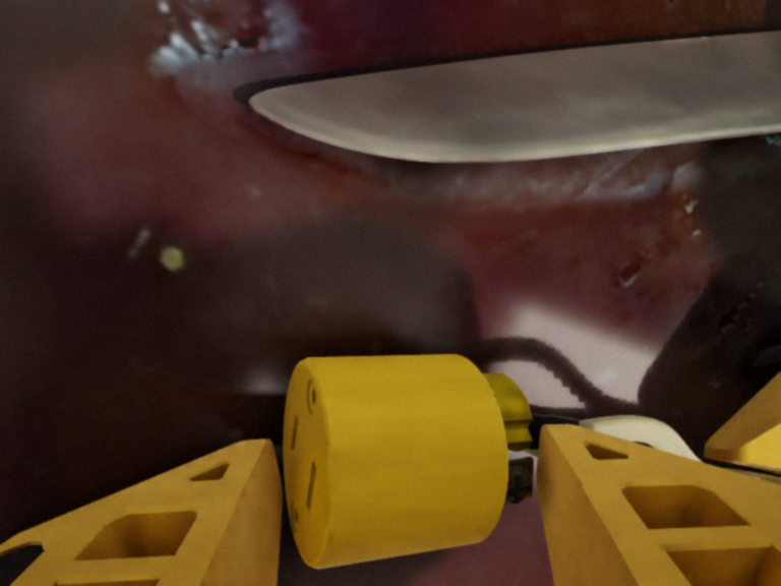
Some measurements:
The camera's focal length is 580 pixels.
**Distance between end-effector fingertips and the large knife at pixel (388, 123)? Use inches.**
2.1 in

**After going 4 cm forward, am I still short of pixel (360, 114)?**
No

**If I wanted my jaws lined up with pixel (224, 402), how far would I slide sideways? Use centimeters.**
3.1 cm to the left

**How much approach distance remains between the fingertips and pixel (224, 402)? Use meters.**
0.009 m

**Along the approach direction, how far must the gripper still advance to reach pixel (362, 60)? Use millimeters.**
44 mm

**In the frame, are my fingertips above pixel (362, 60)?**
No

